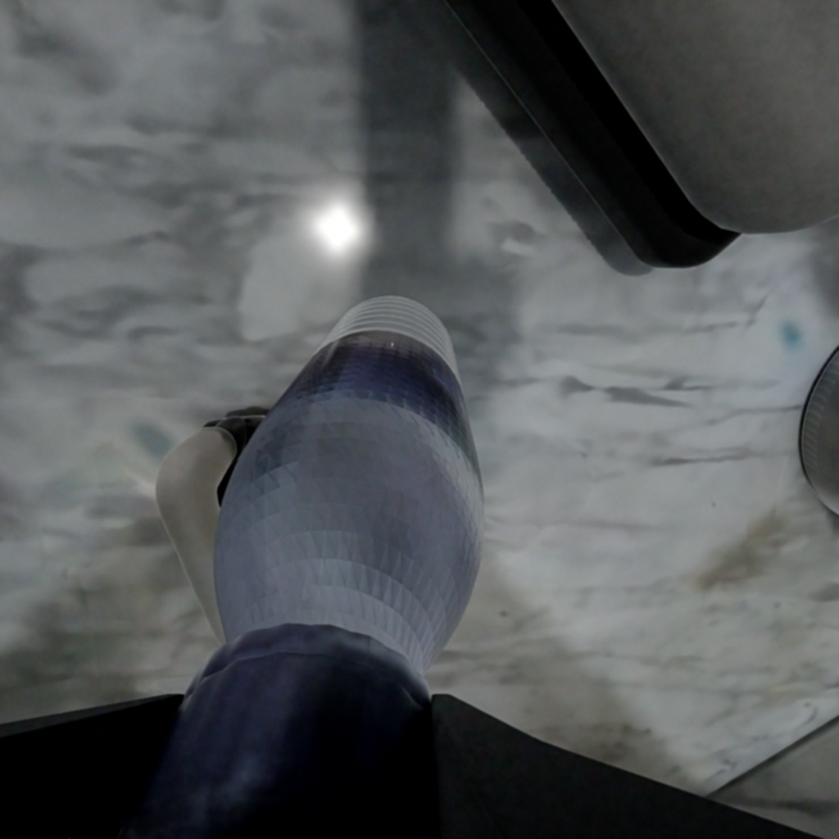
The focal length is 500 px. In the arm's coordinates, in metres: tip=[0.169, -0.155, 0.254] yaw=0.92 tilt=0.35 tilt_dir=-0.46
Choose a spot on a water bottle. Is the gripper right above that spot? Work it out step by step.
Water bottle: pixel (374, 552)
Spot straight below the gripper: (365, 389)
Offset right in the image ≈ 0.010 m
Offset up in the image ≈ 0.020 m, after correcting for the viewing angle (in raw pixels, the point is below the landing spot)
Image right, in the arm's axes = (cos(yaw), sin(yaw)) = (cos(0.92), sin(0.92)) = (0.606, 0.796)
Image up, in the arm's axes = (-sin(yaw), cos(yaw)) = (-0.796, 0.606)
Move = offset right · image right + offset up · image up = 0.010 · (0.606, 0.796) + 0.020 · (-0.796, 0.606) = (-0.010, 0.020) m
Target = tip + move = (0.169, -0.155) + (-0.010, 0.020) = (0.159, -0.135) m
Distance to move = √((-0.010)² + 0.020²) = 0.022 m
Lined up (within 0.02 m)? 0.022 ≥ 0.02, so no
